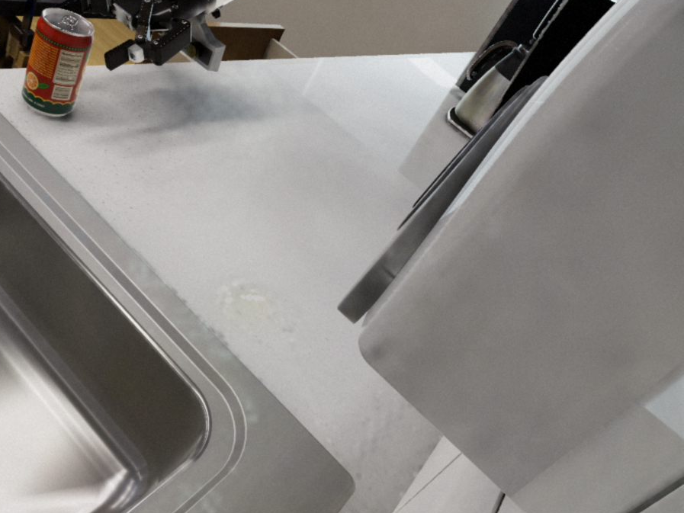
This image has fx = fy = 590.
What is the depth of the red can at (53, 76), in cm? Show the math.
Real size ~ 11.6 cm
Edges: (44, 115), (70, 11)
Size in pixels = sqrt((70 - 44)**2 + (115 - 11)**2) = 107 px
Depth = focal length * real size / size in pixels = 590 * 11.6 / 107 = 64.0 cm
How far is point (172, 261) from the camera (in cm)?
57.5
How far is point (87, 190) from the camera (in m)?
0.597
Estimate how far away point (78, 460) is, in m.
0.517
